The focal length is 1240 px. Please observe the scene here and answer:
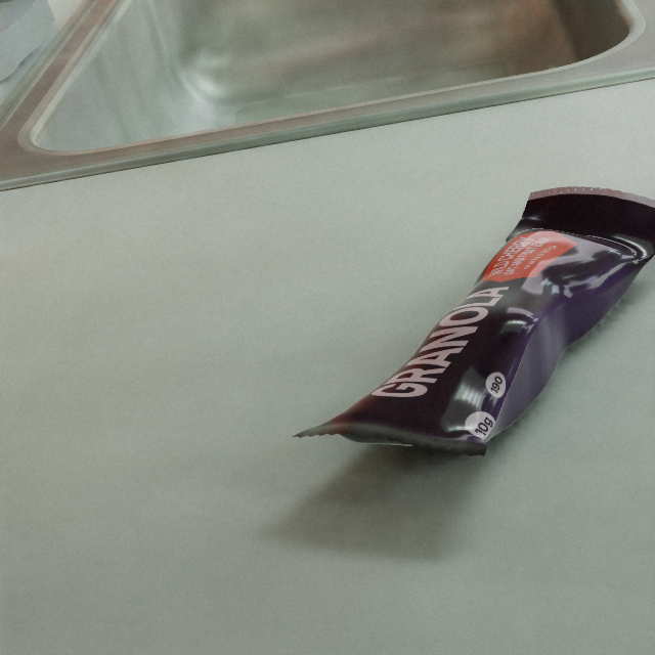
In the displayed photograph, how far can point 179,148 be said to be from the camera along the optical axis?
0.560 meters

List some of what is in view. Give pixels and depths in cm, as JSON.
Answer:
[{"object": "purple snack bar", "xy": [493, 370], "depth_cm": 31.7}]

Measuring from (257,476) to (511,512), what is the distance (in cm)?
7.2

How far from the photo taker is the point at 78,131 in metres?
0.704

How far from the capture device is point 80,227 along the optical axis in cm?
51.0

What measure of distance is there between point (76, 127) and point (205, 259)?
0.275 metres

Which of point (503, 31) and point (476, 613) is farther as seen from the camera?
point (503, 31)

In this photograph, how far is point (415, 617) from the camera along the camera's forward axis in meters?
0.275

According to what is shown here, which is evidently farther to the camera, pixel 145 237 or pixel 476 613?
pixel 145 237

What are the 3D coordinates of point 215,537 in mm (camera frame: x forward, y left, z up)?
(314, 28, -53)

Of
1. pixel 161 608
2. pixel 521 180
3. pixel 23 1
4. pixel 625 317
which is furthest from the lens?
pixel 23 1

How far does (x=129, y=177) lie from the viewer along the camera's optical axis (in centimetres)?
55.0

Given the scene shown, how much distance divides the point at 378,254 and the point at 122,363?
9.8 centimetres

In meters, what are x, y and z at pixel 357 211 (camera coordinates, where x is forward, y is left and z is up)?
(0.470, -0.011, 0.044)

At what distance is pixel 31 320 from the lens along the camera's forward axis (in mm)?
444

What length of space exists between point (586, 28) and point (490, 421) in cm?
51.1

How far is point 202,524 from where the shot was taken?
0.320 metres

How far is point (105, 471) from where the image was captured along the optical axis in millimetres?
350
